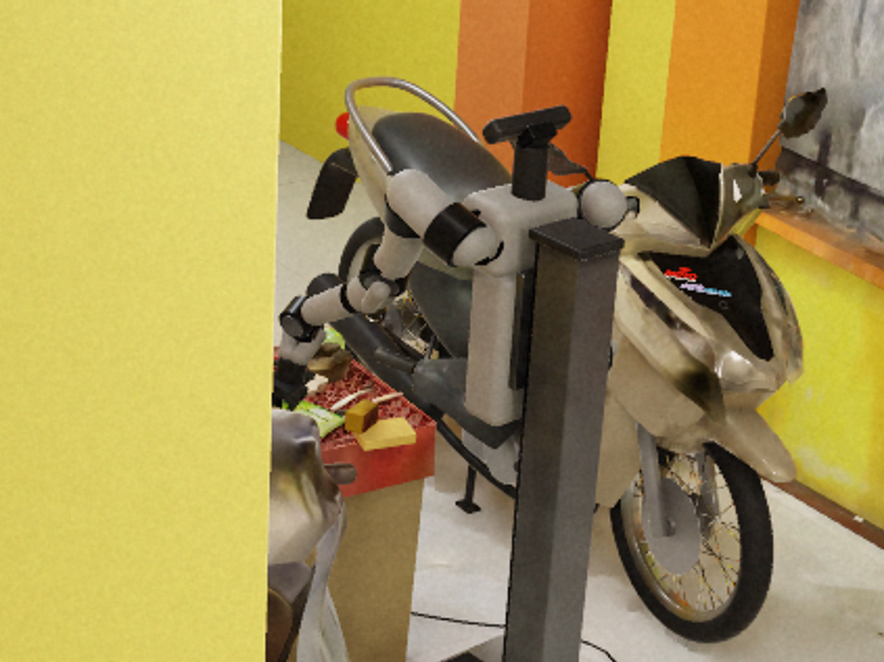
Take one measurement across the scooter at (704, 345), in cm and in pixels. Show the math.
Actual size ≈ 106.2 cm
Opposite edges: (681, 636), (719, 163)
Size in the image = √((719 - 681)² + (636 - 163)²) = 475 px
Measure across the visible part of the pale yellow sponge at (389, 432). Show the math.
Actual size ≈ 11.2 cm
Opposite edges: (355, 438), (411, 429)
Size in the image = √((411 - 355)² + (438 - 429)²) = 57 px
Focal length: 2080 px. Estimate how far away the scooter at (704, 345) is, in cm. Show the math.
Distance from the camera = focal length · actual size / size in the image = 2080 · 106.2 / 475 = 465.0 cm
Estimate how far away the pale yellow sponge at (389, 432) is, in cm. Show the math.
Distance from the camera = focal length · actual size / size in the image = 2080 · 11.2 / 57 = 408.7 cm
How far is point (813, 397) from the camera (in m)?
5.356
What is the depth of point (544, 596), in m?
3.737
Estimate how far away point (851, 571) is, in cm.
507.2
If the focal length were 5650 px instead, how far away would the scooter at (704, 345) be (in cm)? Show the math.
Distance from the camera = focal length · actual size / size in the image = 5650 · 106.2 / 475 = 1263.2 cm
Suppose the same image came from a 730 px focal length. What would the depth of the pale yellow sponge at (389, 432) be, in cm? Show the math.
Distance from the camera = focal length · actual size / size in the image = 730 · 11.2 / 57 = 143.4 cm
